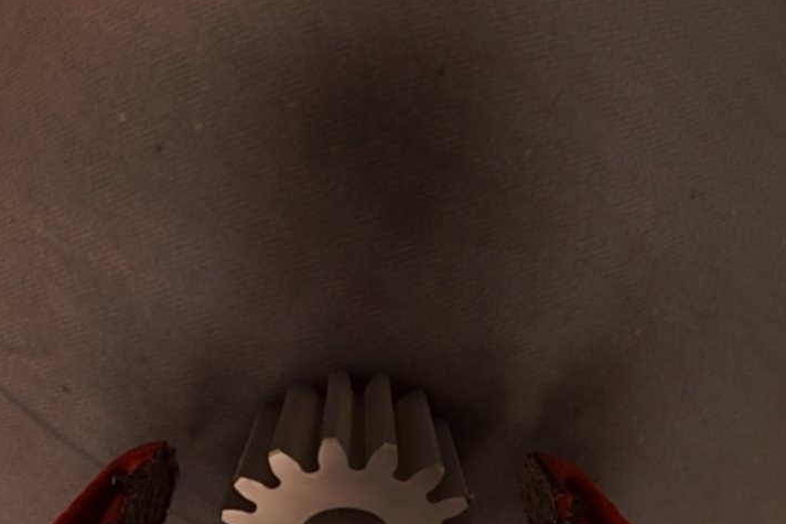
fingertip plane to the spot at x=575, y=183: 1.5 centimetres.
alignment offset from the gripper's centerline to the spot at x=575, y=183: Right: 4.2 centimetres, up: 5.5 centimetres.
